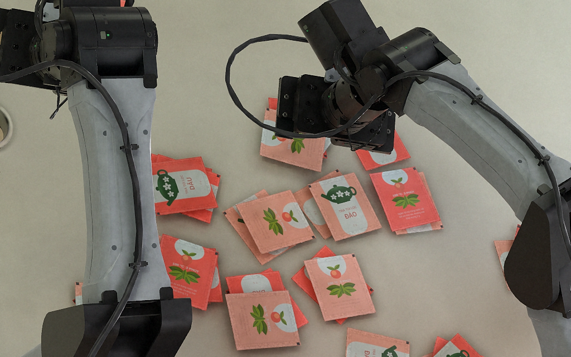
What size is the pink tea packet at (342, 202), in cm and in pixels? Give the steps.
Actual size ≈ 7.5 cm
Endpoints: (331, 178), (358, 234)
Size in pixels = √((358 - 331)² + (234 - 178)²) = 62 px
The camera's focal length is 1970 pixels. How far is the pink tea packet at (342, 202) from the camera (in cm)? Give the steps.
Depth = focal length × actual size / size in pixels = 1970 × 7.5 / 62 = 238.3 cm
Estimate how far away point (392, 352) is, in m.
2.18
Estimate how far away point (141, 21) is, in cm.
159.3
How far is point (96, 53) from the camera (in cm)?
157.5
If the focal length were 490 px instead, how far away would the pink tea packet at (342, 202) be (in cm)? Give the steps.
Depth = focal length × actual size / size in pixels = 490 × 7.5 / 62 = 59.3 cm
